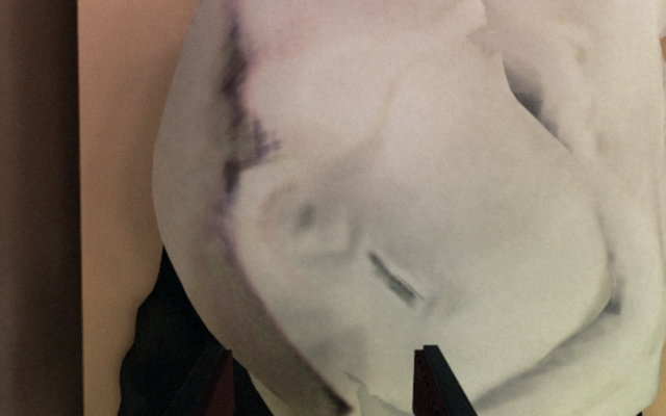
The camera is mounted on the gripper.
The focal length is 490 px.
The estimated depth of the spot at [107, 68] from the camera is 31.0 cm.
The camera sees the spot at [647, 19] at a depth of 24.4 cm.
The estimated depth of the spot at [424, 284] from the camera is 19.4 cm.
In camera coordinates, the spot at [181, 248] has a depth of 20.2 cm.
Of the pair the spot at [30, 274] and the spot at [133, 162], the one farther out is the spot at [30, 274].
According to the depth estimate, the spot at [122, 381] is 29.4 cm from the camera.
